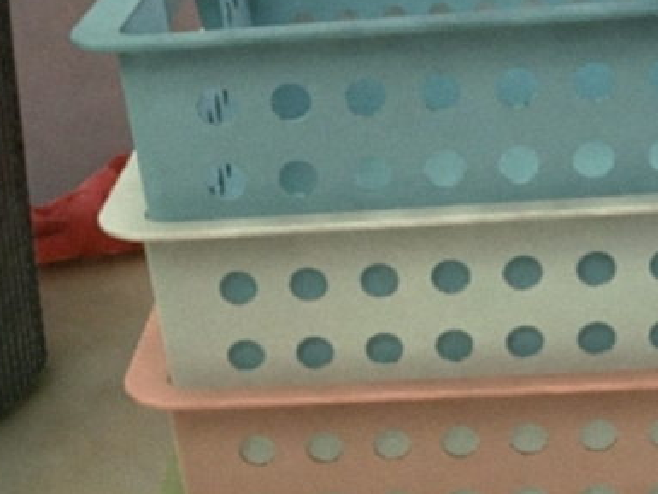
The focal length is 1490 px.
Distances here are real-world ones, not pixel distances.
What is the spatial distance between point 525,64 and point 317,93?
41mm

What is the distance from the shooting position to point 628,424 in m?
0.315

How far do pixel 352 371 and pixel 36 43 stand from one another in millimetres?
540

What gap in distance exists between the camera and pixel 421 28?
0.280 meters

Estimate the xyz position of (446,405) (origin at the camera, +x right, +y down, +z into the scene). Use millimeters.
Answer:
(25, 34, 316)

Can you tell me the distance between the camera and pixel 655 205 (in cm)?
29.0

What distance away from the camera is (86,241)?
0.725m

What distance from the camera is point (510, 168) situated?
447 millimetres

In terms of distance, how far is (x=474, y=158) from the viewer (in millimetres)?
295

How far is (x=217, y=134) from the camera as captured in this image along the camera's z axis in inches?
11.66

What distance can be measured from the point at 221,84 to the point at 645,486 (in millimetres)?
126

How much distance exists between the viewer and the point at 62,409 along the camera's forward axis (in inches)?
23.11

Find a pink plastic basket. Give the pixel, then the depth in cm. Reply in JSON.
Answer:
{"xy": [224, 479], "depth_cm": 32.7}

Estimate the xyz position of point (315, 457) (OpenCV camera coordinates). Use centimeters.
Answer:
(-0.3, 4.6, 32.5)
